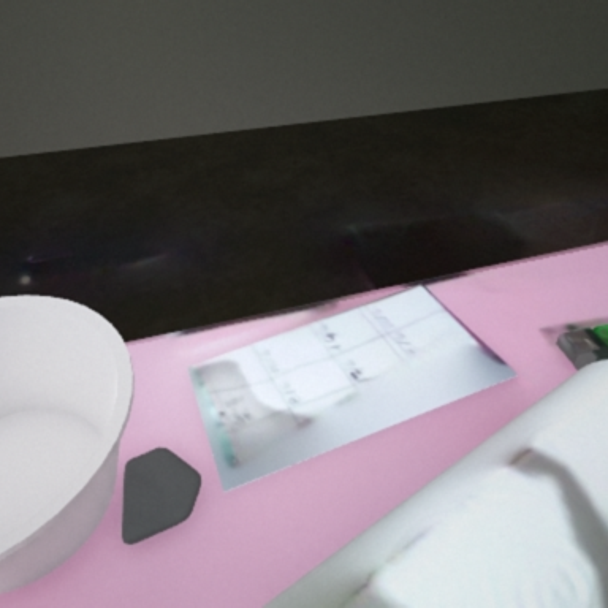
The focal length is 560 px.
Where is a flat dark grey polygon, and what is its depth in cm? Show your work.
Location: (159, 486)
Edge pixels: (161, 448), (161, 531)
Span in the image = 531 − 448 = 83 px
True span ≈ 3.7 cm
Depth = focal length × true span / span in the image = 560 × 3.7 / 83 = 25.0 cm
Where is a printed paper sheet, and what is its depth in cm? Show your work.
Location: (315, 399)
Edge pixels: (205, 429), (466, 326)
Span in the image = √((466 − 205)² + (429 − 326)²) = 281 px
True span ≈ 14.8 cm
Depth = focal length × true span / span in the image = 560 × 14.8 / 281 = 29.5 cm
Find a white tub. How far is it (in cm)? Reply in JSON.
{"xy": [16, 390], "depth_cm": 27.5}
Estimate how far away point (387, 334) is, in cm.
29.9
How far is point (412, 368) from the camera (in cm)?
28.0
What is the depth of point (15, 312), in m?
0.26
